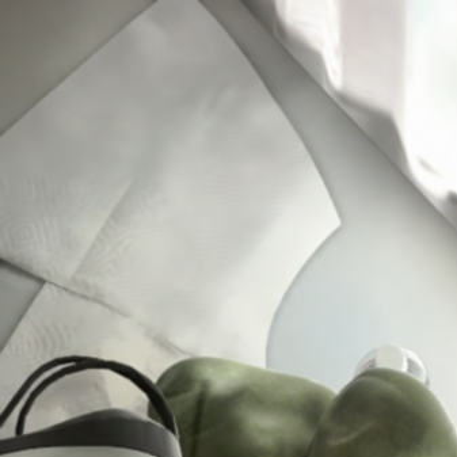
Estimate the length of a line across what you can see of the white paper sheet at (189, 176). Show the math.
Real span ≈ 29.3 cm
Edge pixels: (42, 99), (318, 245)
Span in the image = √((318 - 42)² + (245 - 99)²) = 312 px
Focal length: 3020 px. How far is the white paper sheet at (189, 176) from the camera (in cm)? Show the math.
Depth = focal length · real span / span in the image = 3020 · 29.3 / 312 = 283.6 cm
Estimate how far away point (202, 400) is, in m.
2.340
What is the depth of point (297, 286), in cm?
267.0
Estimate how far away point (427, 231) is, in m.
2.700
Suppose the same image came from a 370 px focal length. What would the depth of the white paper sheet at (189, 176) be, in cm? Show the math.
Depth = focal length · real span / span in the image = 370 · 29.3 / 312 = 34.7 cm
